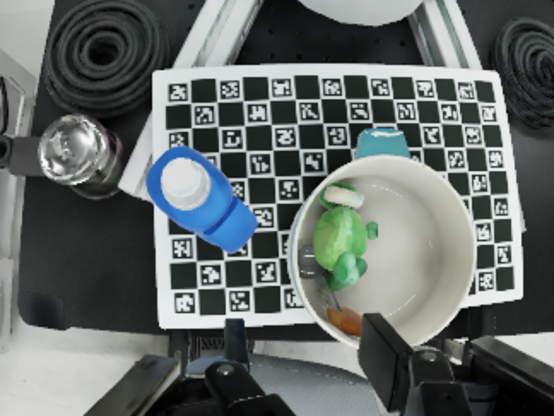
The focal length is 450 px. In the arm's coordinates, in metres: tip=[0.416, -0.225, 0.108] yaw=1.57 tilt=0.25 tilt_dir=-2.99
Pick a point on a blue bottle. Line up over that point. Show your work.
Blue bottle: pixel (228, 219)
Spot straight below the gripper: (270, 294)
Offset right in the image ≈ -0.030 m
Offset up in the image ≈ 0.049 m
Image right, in the arm's axes = (cos(yaw), sin(yaw)) = (cos(1.57), sin(1.57)) = (0.001, 1.000)
Image up, in the arm's axes = (-sin(yaw), cos(yaw)) = (-1.000, 0.001)
Move = offset right * image right + offset up * image up = -0.030 * (0.001, 1.000) + 0.049 * (-1.000, 0.001) = (-0.049, -0.030) m
Goal = tip + move = (0.416, -0.225) + (-0.049, -0.030) = (0.367, -0.255) m
Length of the move = sqrt((-0.049)^2 + (-0.030)^2) = 0.057 m
Already lined up (within 0.02 m)? 0.057 >= 0.02, so no
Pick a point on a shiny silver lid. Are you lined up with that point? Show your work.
Shiny silver lid: pixel (62, 153)
Spot straight below the gripper: (270, 294)
Offset right in the image ≈ -0.156 m
Offset up in the image ≈ 0.106 m
Image right, in the arm's axes = (cos(yaw), sin(yaw)) = (cos(1.57), sin(1.57)) = (0.001, 1.000)
Image up, in the arm's axes = (-sin(yaw), cos(yaw)) = (-1.000, 0.001)
Move = offset right * image right + offset up * image up = -0.156 * (0.001, 1.000) + 0.106 * (-1.000, 0.001) = (-0.106, -0.156) m
Goal = tip + move = (0.416, -0.225) + (-0.106, -0.156) = (0.310, -0.381) m
Length of the move = sqrt((-0.106)^2 + (-0.156)^2) = 0.189 m
Lined up (within 0.02 m)? 0.189 >= 0.02, so no
